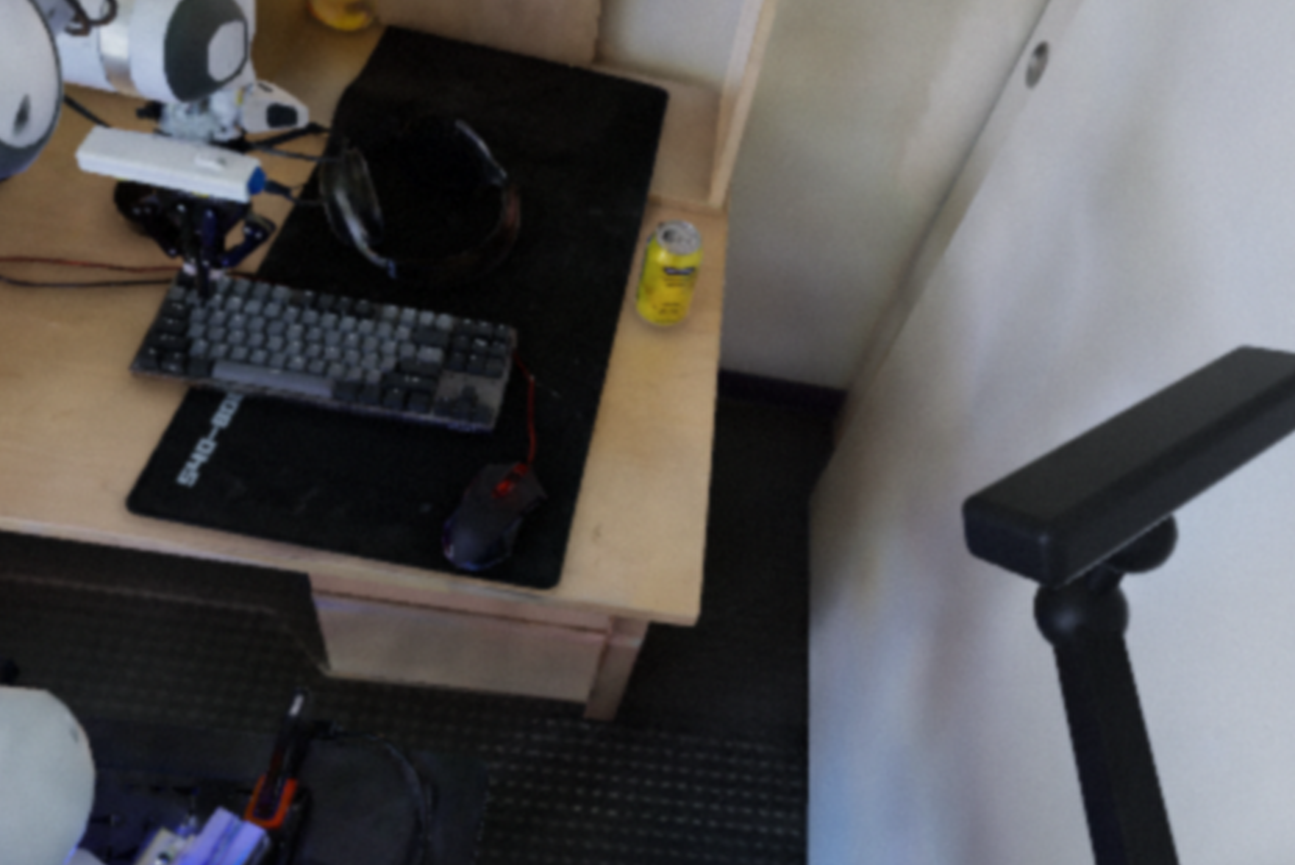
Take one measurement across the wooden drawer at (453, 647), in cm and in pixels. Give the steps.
Actual size ≈ 39.6 cm
Edges: (319, 629), (595, 667)
Size in pixels = sqrt((595 - 319)^2 + (667 - 629)^2) = 279 px
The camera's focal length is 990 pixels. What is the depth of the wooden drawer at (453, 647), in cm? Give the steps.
Depth = focal length * actual size / size in pixels = 990 * 39.6 / 279 = 140.5 cm
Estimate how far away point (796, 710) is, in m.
1.724
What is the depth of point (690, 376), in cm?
114.9
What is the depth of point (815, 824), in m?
1.559
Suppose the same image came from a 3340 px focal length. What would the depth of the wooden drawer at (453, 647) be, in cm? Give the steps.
Depth = focal length * actual size / size in pixels = 3340 * 39.6 / 279 = 474.1 cm
